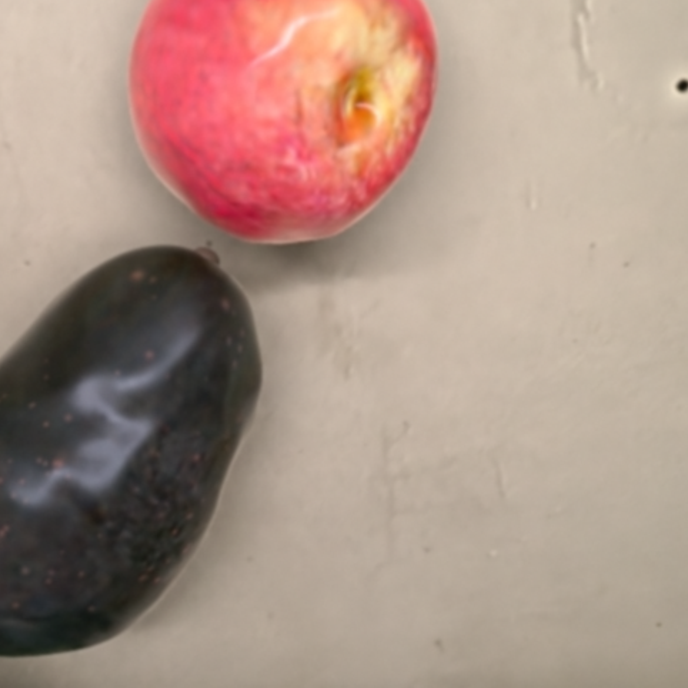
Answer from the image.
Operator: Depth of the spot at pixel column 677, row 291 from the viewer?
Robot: 25 cm
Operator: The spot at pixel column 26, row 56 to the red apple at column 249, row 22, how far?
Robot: 7 cm
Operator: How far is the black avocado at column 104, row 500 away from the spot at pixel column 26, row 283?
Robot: 7 cm
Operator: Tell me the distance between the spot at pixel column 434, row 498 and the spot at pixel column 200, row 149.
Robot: 12 cm
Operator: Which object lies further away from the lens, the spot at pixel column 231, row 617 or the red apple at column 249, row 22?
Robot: The spot at pixel column 231, row 617
